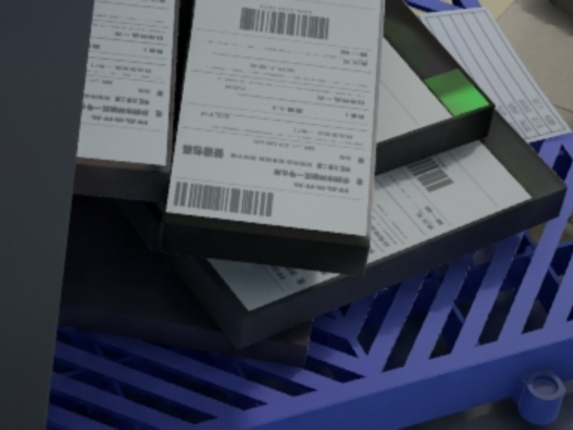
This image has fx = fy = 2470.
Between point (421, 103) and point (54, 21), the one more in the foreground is point (54, 21).
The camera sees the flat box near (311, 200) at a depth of 95.1 centimetres.
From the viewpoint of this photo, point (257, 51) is 100.7 centimetres away.
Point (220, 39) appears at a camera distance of 100.9 centimetres.
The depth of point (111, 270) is 99.9 centimetres.
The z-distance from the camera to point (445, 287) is 103.5 centimetres.
